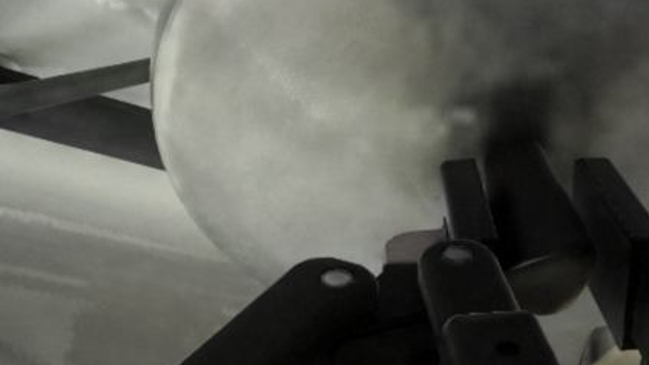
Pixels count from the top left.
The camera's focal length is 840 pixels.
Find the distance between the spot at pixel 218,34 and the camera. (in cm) 15.9 cm
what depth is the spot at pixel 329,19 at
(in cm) 15.3 cm
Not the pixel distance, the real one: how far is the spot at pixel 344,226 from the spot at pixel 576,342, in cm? 24.1 cm
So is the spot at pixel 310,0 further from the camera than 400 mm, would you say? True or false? False
